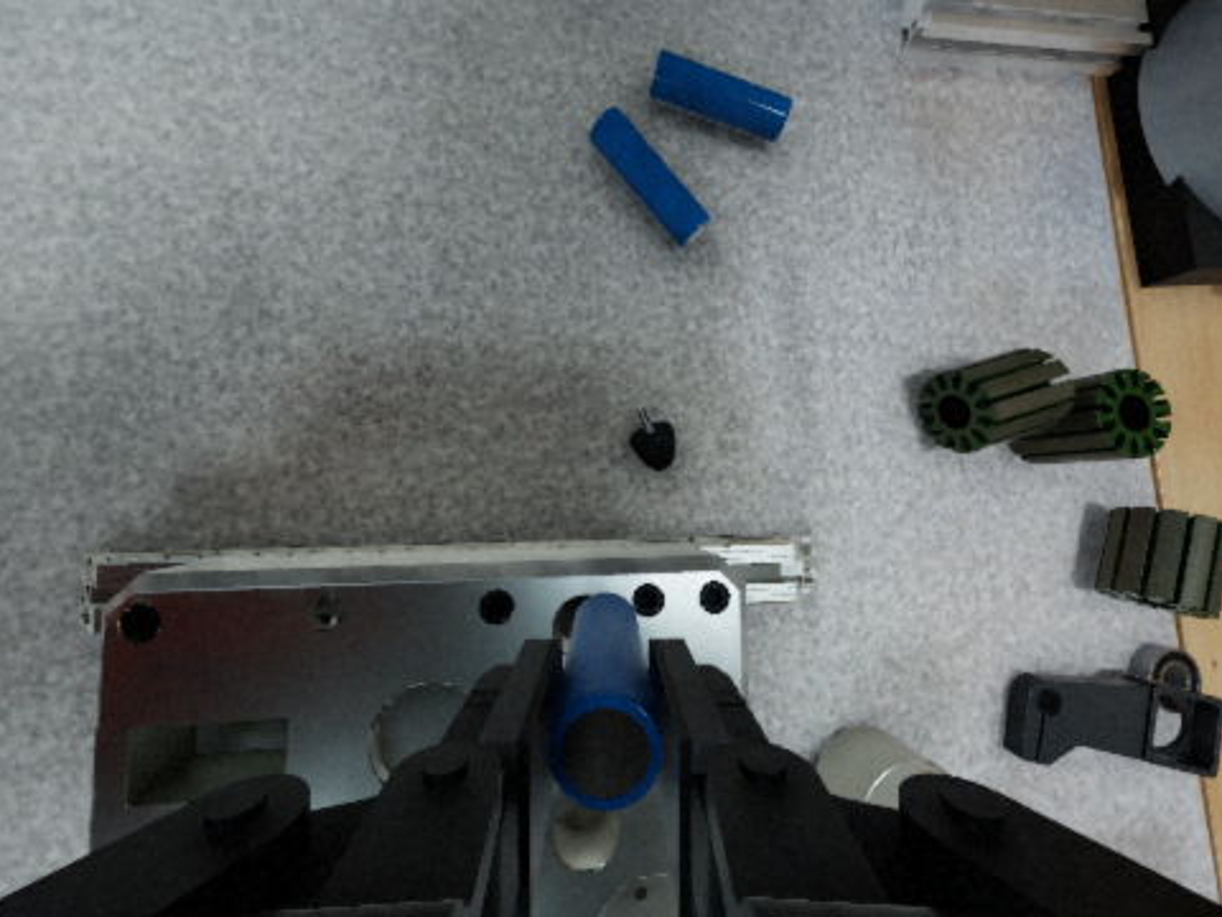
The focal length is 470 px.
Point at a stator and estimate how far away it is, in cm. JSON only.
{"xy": [966, 426], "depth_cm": 21.2}
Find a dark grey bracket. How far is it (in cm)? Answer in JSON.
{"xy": [1050, 732], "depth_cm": 22.0}
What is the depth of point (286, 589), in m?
0.131
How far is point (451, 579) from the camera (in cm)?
13.7
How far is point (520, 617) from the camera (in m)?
0.139
